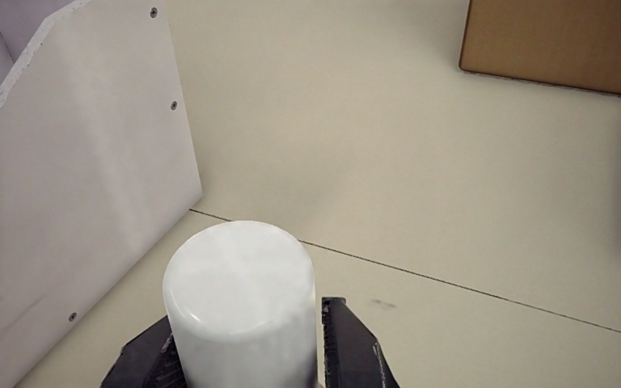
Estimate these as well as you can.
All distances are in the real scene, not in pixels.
Euclidean distance the spot at pixel x=240, y=323 to the spot at pixel x=470, y=62	36.3 cm
the spot at pixel x=173, y=13 depth estimate	48.9 cm
estimated depth of the spot at pixel x=240, y=323	8.4 cm
the spot at pixel x=204, y=367 depth estimate	9.1 cm
the spot at pixel x=280, y=128 distance from lens	38.0 cm
